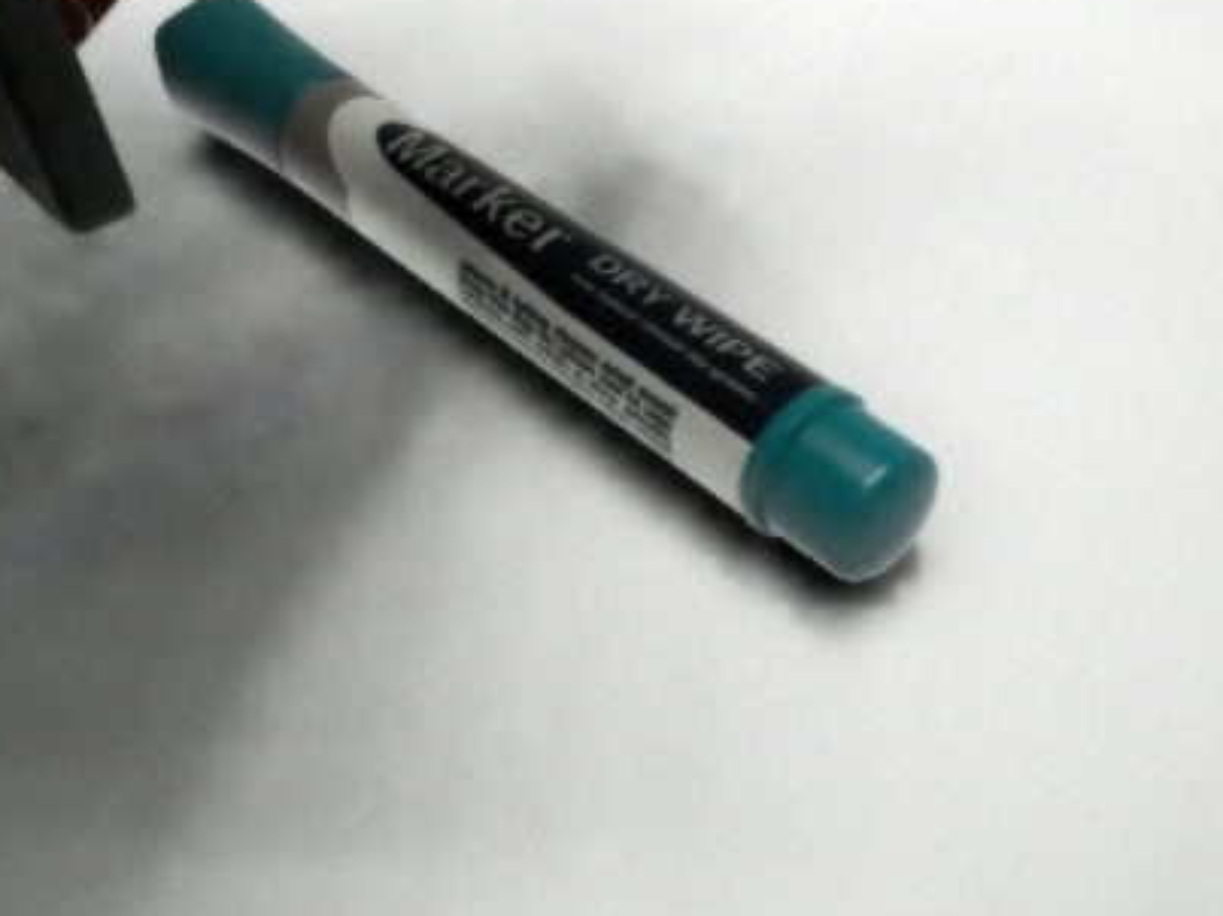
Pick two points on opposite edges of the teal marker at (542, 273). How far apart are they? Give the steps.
Physical span ≈ 1.5 cm
Opposite edges: (501, 336), (579, 220)
Span in the image = sqrt((579 - 501)^2 + (336 - 220)^2) = 140 px
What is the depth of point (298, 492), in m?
0.149
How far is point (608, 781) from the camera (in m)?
0.120
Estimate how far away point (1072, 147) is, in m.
0.175
